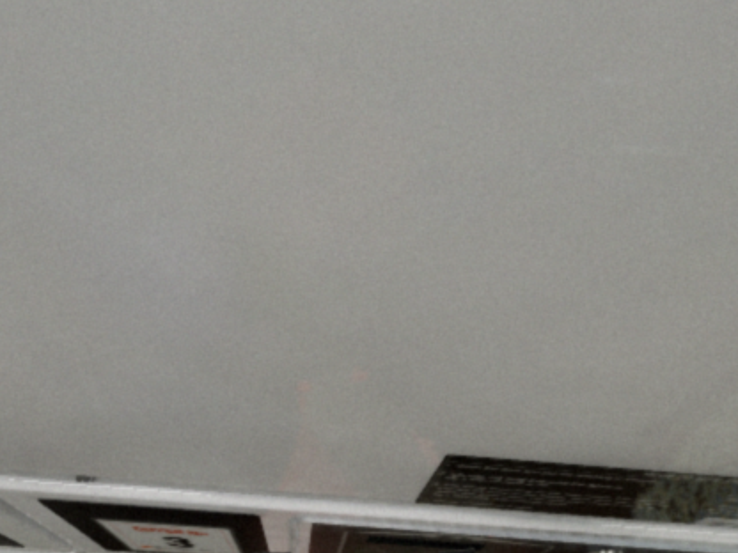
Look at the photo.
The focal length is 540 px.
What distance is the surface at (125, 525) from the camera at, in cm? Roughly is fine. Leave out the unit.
34

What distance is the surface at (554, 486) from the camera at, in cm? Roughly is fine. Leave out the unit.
24

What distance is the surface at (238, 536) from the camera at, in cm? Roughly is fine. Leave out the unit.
35

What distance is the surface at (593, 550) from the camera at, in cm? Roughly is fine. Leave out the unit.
33

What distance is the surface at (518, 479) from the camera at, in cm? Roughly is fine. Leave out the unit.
23

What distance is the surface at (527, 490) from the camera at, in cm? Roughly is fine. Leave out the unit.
24

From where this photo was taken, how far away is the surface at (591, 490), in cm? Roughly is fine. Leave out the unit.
24

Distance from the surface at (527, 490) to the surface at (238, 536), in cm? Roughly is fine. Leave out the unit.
19

